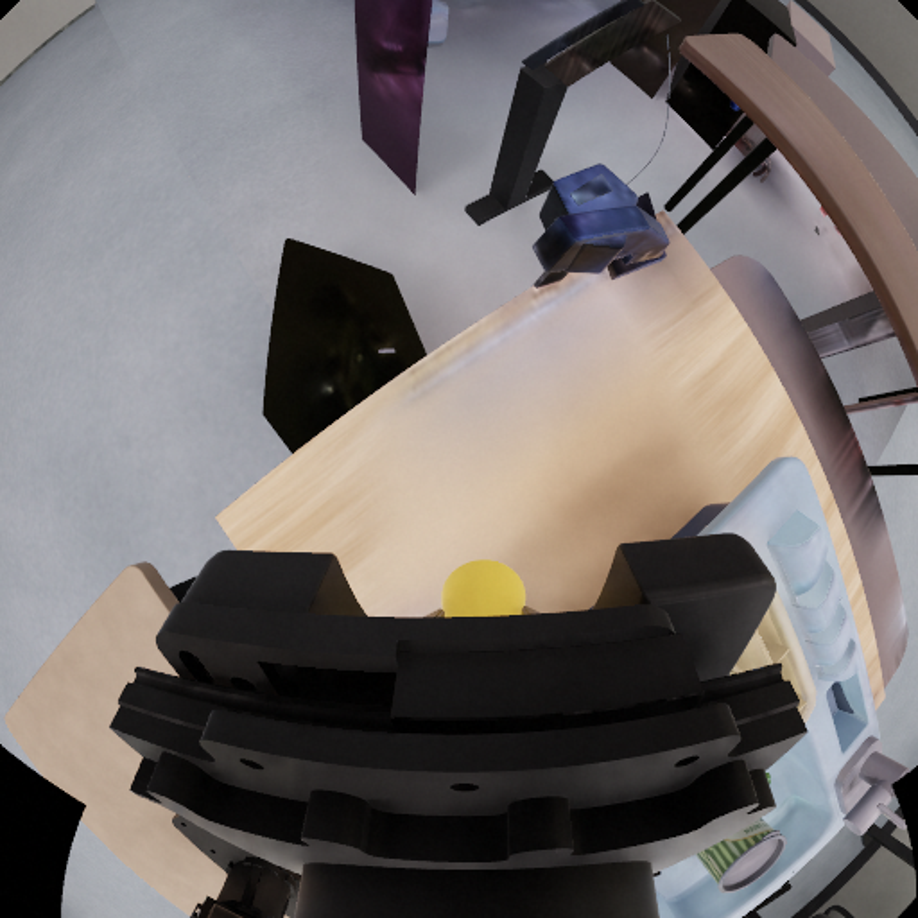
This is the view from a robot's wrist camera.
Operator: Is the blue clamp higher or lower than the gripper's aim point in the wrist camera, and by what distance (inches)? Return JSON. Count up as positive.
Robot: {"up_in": 5.8}
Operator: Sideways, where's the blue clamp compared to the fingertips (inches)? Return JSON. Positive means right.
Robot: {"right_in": 2.2}
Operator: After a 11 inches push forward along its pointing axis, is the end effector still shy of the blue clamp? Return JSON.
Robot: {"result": false}
